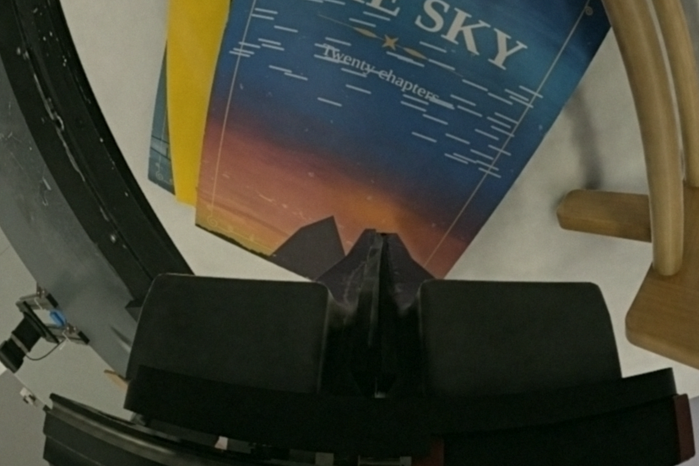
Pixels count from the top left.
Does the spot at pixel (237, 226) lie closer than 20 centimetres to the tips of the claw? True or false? True
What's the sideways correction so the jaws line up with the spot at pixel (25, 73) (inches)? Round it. About 15 inches left.
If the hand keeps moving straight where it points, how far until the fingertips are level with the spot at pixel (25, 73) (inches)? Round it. 6 inches from the fingertips.
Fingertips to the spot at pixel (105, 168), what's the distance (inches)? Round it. It's 12 inches.
